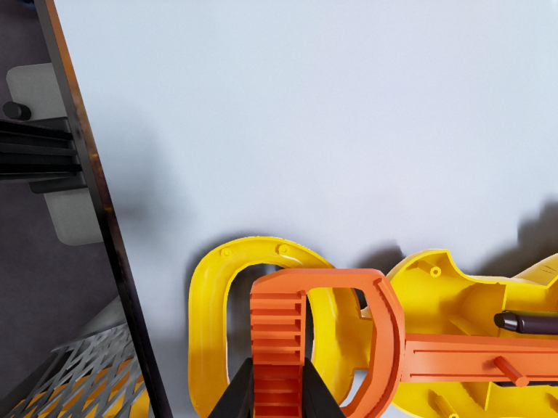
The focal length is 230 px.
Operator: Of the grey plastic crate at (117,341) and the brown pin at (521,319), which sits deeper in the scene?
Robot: Farther: the grey plastic crate
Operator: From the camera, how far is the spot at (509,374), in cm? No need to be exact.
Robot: Roughly 8 centimeters from the viewpoint.
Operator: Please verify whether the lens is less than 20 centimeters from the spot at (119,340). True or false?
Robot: false
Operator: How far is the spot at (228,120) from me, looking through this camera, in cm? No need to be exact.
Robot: About 10 centimeters from the camera.
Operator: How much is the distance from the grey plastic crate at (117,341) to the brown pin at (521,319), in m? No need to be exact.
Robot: About 0.62 meters apart.
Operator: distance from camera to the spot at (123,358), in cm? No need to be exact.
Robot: It's roughly 41 centimeters from the lens.
